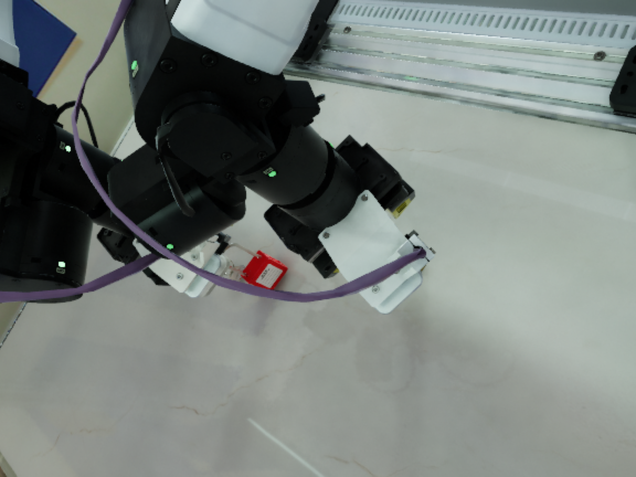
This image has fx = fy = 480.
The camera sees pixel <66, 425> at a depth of 72 cm.
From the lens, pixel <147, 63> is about 21 cm away.
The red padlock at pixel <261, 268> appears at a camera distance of 58 cm.
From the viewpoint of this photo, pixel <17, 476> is 74 cm away.
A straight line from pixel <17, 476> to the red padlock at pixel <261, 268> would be 51 cm long.
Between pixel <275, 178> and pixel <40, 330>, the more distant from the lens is pixel <40, 330>.
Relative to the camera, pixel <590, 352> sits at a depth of 42 cm.
